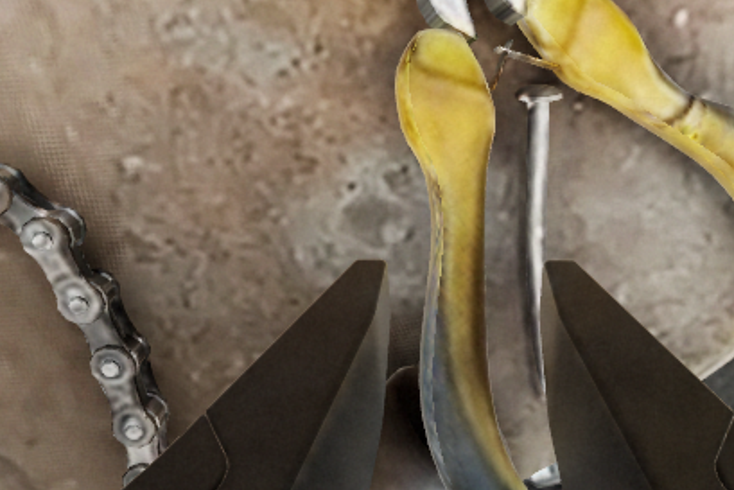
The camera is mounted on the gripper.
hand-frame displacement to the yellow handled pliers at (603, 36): Right 2 cm; up 3 cm; forward 3 cm
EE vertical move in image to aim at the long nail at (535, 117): Up
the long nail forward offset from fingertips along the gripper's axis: 3 cm
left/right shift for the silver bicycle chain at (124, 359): Left 6 cm
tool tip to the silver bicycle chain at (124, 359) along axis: 2 cm
